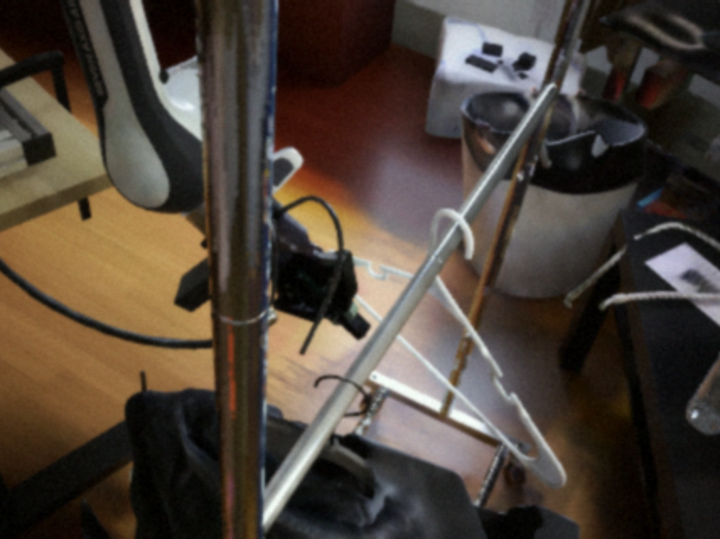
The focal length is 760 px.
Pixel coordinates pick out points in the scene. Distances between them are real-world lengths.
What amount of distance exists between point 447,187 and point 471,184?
1.242 feet

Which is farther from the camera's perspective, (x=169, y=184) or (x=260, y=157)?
(x=169, y=184)

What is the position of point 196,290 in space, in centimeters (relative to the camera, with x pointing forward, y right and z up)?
(74.8, -16.0, -2.1)

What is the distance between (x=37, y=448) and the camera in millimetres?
1480

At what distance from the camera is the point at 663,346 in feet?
3.982

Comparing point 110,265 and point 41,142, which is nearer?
point 41,142

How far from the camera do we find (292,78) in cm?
253.8

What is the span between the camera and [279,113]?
2.379 metres

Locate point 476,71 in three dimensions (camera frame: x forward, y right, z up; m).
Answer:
(2.259, 0.350, 0.595)

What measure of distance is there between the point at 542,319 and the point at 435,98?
80.1cm

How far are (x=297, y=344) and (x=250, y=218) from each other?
56.98 inches

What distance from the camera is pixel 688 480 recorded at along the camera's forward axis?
1041 millimetres

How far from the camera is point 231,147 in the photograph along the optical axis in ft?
0.859

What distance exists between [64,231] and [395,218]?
848mm

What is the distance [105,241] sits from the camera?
74.98 inches

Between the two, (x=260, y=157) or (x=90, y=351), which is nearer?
(x=260, y=157)

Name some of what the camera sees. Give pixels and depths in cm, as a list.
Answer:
- white rope (619, 298): 125.2 cm
- paper card (670, 263): 134.8 cm
- white hangers (543, 467): 78.4 cm
- clothes hanging rack (228, 150): 26.3 cm

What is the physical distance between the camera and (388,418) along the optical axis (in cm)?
159.3
